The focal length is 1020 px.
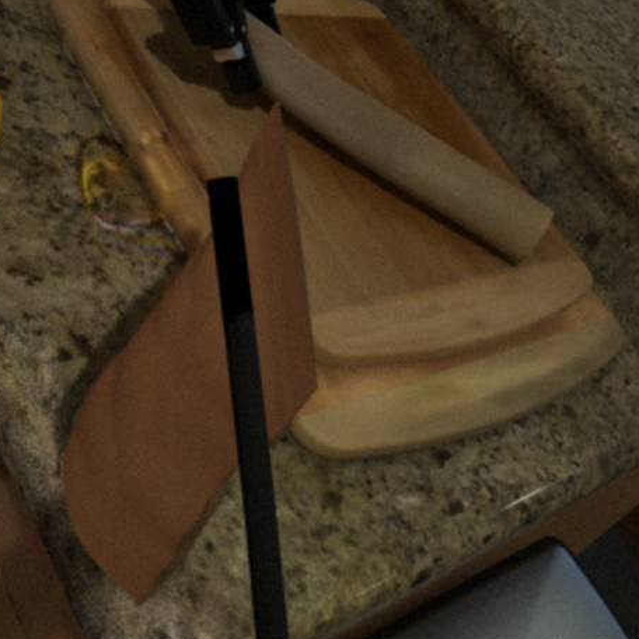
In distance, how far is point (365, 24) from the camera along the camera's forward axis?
2.817 ft

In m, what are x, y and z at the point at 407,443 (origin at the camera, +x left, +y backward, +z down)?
(-0.052, -0.605, 0.071)

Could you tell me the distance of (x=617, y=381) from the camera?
0.754 m

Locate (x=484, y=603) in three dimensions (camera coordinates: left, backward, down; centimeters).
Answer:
(-13.4, -84.1, 22.5)

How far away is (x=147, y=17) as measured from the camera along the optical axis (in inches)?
28.42

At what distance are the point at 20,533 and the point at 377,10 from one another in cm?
53.1

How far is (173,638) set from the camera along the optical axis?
0.487m

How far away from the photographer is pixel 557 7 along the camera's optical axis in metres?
0.867

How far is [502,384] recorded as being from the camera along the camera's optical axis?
670 mm

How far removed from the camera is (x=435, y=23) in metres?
0.917

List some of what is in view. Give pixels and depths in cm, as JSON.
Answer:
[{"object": "light tan cylinder", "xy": [381, 140], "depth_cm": 68.6}, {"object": "brown pointed sheet", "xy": [128, 444], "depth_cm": 45.9}]

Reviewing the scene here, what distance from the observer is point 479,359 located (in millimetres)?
676

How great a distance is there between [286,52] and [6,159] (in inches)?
7.74
